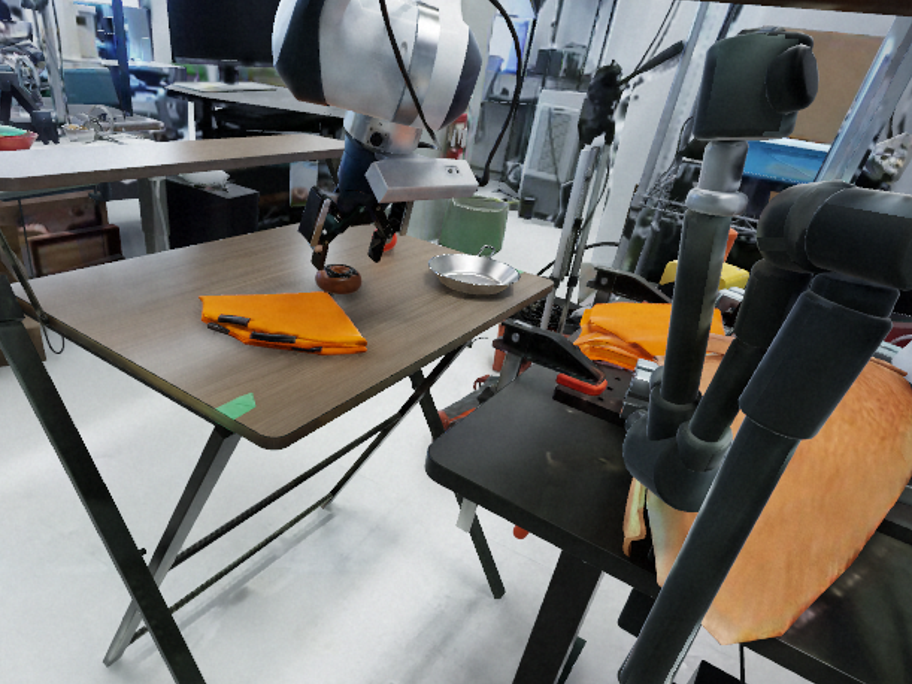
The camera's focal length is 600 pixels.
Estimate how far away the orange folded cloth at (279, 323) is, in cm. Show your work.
True size ≈ 16.3 cm
Opposite edges: (206, 323), (352, 323)
Size in the image = 352 − 206 = 146 px
Distance from the camera = focal length × true size ÷ size in the image = 600 × 16.3 ÷ 146 = 67.0 cm
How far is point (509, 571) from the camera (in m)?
1.388
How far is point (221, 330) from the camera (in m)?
0.660
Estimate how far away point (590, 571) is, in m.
0.715
